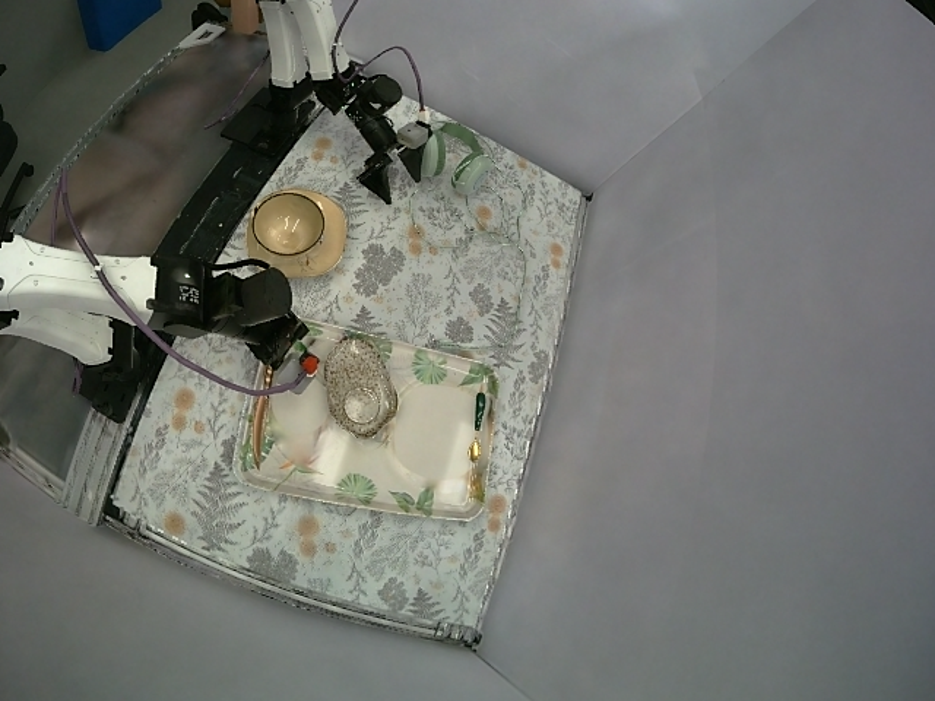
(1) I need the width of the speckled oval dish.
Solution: 11.8cm
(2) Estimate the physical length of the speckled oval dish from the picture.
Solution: 17.6cm
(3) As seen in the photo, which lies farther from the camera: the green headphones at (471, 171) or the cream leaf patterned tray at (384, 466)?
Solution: the green headphones
